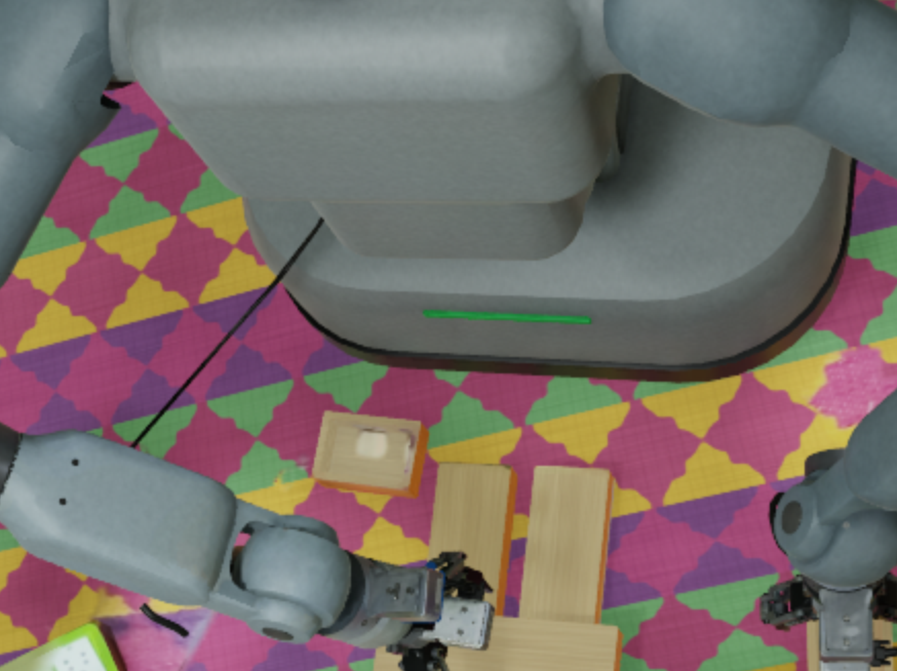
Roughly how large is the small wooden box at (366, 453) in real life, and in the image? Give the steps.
Physical size: about 11.6 cm
Endpoints: (316, 447), (424, 460)
Size in pixels = sqrt((424 - 316)^2 + (460 - 447)^2) = 109 px
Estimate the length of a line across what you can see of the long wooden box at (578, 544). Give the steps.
Physical size: about 8.0 cm
Endpoints: (527, 539), (607, 547)
Size in pixels = sqrt((607 - 527)^2 + (547 - 539)^2) = 80 px
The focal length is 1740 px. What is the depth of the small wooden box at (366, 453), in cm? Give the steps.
Distance = focal length * physical size / size in pixels = 1740 * 11.6 / 109 = 185.2 cm
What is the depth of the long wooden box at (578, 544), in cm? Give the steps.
Distance = focal length * physical size / size in pixels = 1740 * 8.0 / 80 = 174.0 cm
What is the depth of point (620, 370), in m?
1.72
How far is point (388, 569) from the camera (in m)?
1.48
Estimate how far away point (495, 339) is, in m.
1.69
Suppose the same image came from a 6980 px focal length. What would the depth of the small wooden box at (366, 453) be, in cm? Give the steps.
Distance = focal length * physical size / size in pixels = 6980 * 11.6 / 109 = 742.8 cm
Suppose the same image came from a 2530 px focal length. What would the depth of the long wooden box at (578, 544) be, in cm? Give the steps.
Distance = focal length * physical size / size in pixels = 2530 * 8.0 / 80 = 253.0 cm
